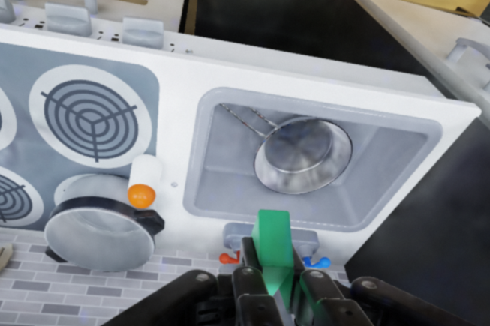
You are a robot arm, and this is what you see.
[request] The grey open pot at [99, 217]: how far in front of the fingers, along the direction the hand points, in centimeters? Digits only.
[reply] 24.2
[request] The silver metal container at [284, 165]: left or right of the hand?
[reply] right
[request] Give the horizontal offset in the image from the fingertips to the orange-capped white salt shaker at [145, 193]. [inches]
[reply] left: 3.7
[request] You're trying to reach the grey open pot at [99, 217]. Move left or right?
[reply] left
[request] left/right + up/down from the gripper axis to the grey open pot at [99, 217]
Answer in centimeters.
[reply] left: 17.7, down: 6.5
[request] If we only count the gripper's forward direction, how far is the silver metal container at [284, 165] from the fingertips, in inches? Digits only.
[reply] 11.5
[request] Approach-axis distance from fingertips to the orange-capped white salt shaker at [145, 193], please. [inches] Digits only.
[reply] 5.8
